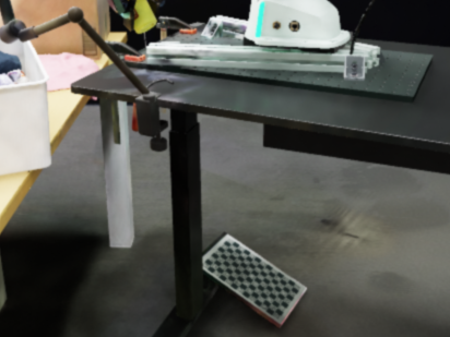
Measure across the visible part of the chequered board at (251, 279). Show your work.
True size ~ 31.5 cm
Edges: (206, 248), (292, 308)
Apparent size = sqrt((292 - 206)**2 + (308 - 248)**2) = 105 px
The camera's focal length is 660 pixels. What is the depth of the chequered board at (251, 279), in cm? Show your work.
Depth = focal length * true size / apparent size = 660 * 31.5 / 105 = 198.0 cm
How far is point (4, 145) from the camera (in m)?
1.106
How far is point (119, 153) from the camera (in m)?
2.165
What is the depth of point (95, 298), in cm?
202.9
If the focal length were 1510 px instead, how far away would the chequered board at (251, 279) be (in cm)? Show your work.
Depth = focal length * true size / apparent size = 1510 * 31.5 / 105 = 453.0 cm
